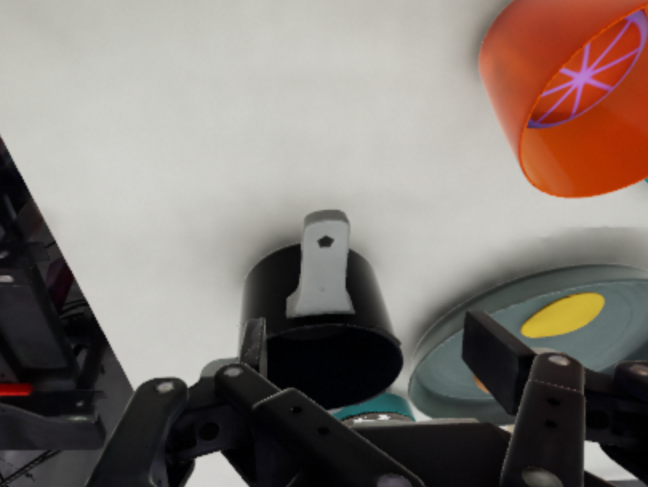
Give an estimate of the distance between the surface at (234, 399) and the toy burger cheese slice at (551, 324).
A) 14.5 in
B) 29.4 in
A
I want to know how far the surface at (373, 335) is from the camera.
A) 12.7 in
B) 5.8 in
A
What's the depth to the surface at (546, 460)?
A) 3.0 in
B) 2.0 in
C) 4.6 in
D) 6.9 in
A
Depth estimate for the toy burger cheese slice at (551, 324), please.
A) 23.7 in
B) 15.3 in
B
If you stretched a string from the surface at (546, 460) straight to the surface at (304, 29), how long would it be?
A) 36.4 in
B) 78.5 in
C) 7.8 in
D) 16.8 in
C
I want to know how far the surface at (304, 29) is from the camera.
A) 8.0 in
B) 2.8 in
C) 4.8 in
A
